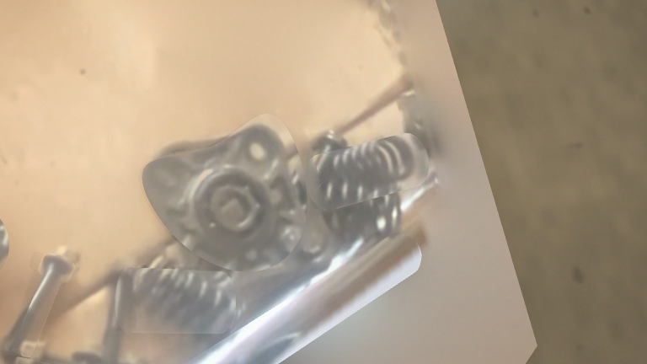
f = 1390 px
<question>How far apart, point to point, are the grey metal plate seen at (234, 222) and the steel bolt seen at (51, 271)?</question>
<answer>0.084 m.</answer>
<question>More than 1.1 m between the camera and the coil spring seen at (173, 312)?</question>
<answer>No.</answer>
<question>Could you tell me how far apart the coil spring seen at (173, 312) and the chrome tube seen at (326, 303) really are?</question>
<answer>0.068 m.</answer>
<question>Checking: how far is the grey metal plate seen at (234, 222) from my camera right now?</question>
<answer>0.547 m.</answer>
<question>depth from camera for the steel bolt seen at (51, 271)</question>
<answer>0.492 m.</answer>
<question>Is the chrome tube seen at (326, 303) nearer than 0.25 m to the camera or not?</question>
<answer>No.</answer>
